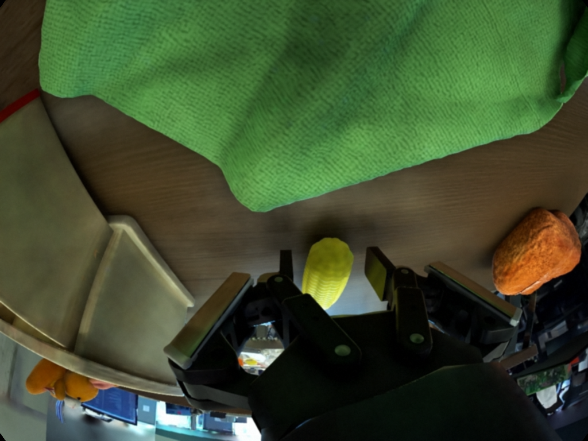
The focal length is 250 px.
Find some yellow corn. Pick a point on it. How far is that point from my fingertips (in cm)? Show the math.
Where the fingertips would meet: at (328, 259), depth ~ 17.0 cm
Yellow corn: at (327, 283), depth ~ 15.7 cm
Ahead = object depth - fingertip depth = 15.7 - 17.0 = -1.3 cm
Right of the fingertips ~ -0.2 cm
Down from the fingertips ~ 1.4 cm
Straight-line distance = sqrt(ahead**2 + right**2 + down**2) = sqrt((-1.3)**2 + (-0.2)**2 + 1.4**2) = 1.9 cm
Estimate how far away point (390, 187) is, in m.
0.136
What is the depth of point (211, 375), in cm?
6.5
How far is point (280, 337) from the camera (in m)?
0.109
